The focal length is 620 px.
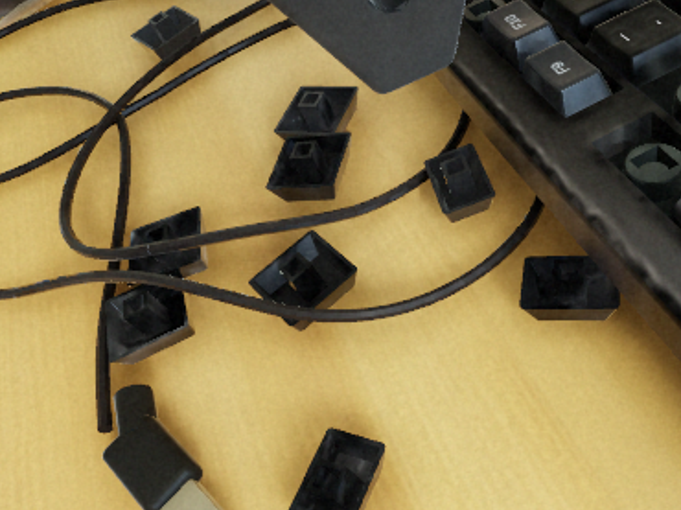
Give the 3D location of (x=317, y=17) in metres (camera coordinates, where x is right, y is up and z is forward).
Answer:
(-0.002, 0.033, 0.093)

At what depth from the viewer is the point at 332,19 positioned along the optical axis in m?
0.093

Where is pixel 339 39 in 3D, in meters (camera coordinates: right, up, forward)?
(0.001, 0.031, 0.096)

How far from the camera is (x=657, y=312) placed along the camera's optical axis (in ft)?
0.289

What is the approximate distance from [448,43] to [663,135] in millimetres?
45

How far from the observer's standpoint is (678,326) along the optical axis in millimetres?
84

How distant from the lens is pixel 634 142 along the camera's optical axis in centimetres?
11.4

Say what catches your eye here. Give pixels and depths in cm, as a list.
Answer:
- black keycap [459,170]: 13.7 cm
- black cable [227,234]: 14.4 cm

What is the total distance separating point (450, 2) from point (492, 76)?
0.039 m

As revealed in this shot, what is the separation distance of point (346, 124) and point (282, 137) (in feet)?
0.055

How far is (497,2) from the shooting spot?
0.494 ft

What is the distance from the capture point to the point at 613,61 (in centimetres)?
12.1

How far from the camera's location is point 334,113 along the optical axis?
172 mm

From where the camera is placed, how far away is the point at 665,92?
0.120 meters
